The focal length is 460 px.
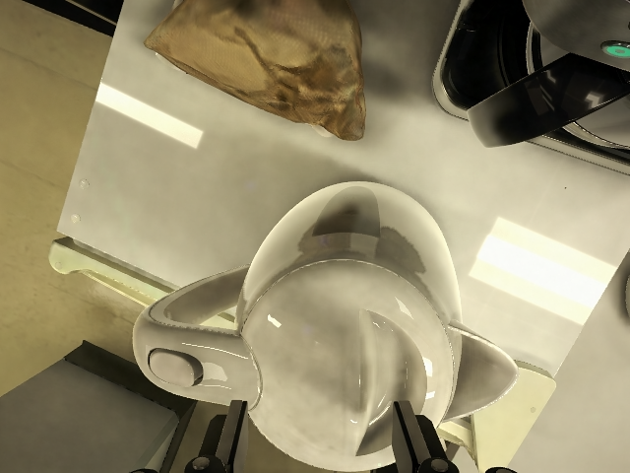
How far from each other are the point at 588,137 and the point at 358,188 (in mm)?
154

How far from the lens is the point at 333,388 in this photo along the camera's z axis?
0.652ft

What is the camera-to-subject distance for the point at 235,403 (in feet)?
0.602

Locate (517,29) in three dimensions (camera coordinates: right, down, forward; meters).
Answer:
(0.143, -0.146, 0.321)

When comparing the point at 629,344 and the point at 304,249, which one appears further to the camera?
the point at 629,344

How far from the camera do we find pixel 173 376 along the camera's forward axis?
224 millimetres

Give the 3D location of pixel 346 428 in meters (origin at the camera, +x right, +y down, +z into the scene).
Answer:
(0.014, 0.085, 0.203)

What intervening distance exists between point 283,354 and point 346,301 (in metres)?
0.037

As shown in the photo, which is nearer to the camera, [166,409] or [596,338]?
[596,338]

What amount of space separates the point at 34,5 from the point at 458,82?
1318 mm

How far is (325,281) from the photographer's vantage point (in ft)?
0.674

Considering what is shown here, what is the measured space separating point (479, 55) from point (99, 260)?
0.384 m

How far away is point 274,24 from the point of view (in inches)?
12.44

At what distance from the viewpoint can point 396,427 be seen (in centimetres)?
17.9

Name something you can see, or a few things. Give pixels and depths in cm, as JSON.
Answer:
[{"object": "white kettle", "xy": [376, 292], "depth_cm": 20.2}]

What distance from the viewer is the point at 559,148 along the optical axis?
0.350 meters

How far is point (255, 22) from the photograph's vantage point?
314 millimetres
